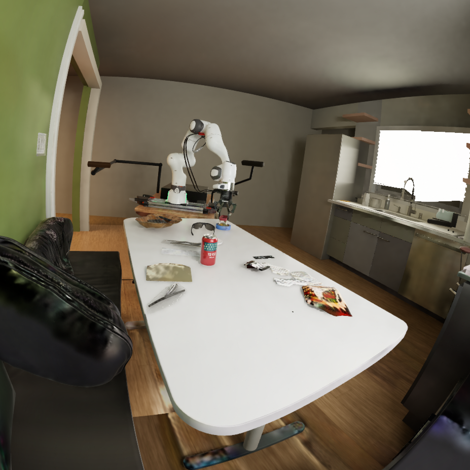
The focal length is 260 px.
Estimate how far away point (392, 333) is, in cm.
66.4
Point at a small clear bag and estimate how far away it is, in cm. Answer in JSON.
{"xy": [176, 293], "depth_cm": 76.3}
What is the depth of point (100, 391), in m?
0.53
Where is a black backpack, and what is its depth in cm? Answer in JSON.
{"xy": [32, 333], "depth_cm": 40.0}
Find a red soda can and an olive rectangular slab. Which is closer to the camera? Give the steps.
Red soda can: at (208, 259), depth ≈ 102.2 cm
Olive rectangular slab: at (175, 276), depth ≈ 87.9 cm
Depths: 87.9 < 102.2
Answer: olive rectangular slab
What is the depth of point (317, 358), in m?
0.55
